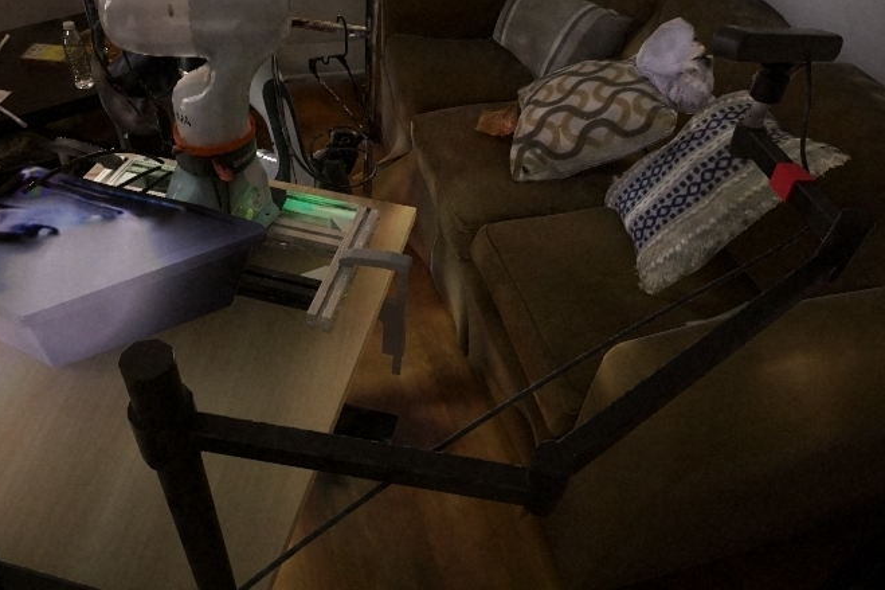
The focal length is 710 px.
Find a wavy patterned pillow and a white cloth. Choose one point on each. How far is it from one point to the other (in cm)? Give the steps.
Wavy patterned pillow: at (583, 129), depth ~ 185.3 cm
White cloth: at (670, 62), depth ~ 184.2 cm
Difference in the image plane ~ 28.4 cm
Depth difference = 185.3 - 184.2 = 1.1 cm
Total distance = sqrt(difference in the image plane**2 + depth difference**2) = sqrt(28.4**2 + 1.1**2) = 28.4 cm
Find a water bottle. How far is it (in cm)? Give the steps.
Pixel: (85, 74)
Edge pixels: (67, 21), (86, 88)
Apparent size = sqrt((86 - 67)**2 + (88 - 21)**2) = 70 px
True size ~ 20.0 cm
Distance from the camera = focal length * true size / apparent size = 710 * 20.0 / 70 = 202.9 cm
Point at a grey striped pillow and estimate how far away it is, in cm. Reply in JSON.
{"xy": [528, 18], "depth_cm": 244.5}
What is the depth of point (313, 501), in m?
1.724
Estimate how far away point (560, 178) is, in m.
1.961
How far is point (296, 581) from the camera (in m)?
1.586
